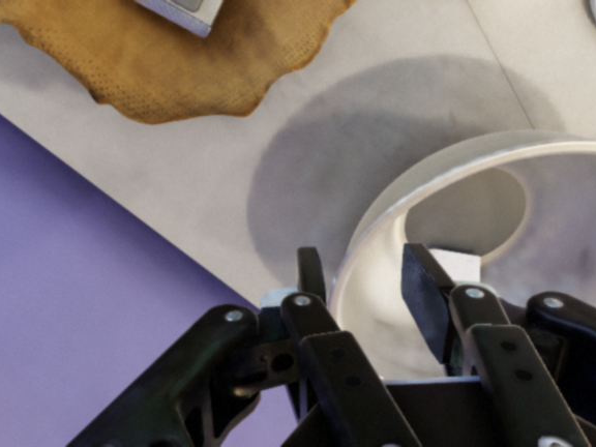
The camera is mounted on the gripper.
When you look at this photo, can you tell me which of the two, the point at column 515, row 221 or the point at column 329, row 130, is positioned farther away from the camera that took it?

The point at column 515, row 221

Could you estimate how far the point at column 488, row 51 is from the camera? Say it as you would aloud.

Ten inches

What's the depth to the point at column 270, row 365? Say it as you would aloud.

Five inches

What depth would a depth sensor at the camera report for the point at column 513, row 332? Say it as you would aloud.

Four inches

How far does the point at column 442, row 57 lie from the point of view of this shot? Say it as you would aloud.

Ten inches

